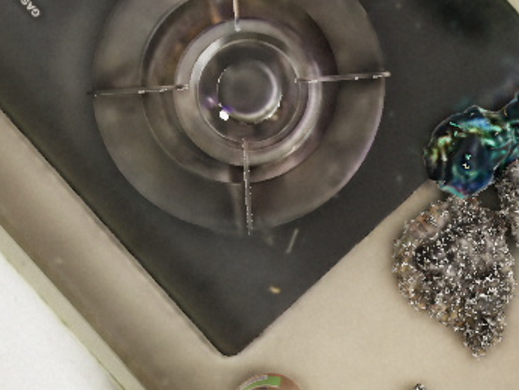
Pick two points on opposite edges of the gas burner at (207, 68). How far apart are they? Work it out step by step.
True size ≈ 25.1 cm
Endpoints: (107, 18), (368, 149)
Size in pixels = √((368 − 107)² + (149 − 18)²) = 292 px
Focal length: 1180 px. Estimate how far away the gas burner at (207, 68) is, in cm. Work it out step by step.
Distance from the camera = focal length × true size / size in pixels = 1180 × 25.1 / 292 = 101.4 cm
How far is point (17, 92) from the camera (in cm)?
104.0
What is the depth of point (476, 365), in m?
1.081
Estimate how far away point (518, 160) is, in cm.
106.8
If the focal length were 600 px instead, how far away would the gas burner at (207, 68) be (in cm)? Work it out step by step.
Distance from the camera = focal length × true size / size in pixels = 600 × 25.1 / 292 = 51.6 cm
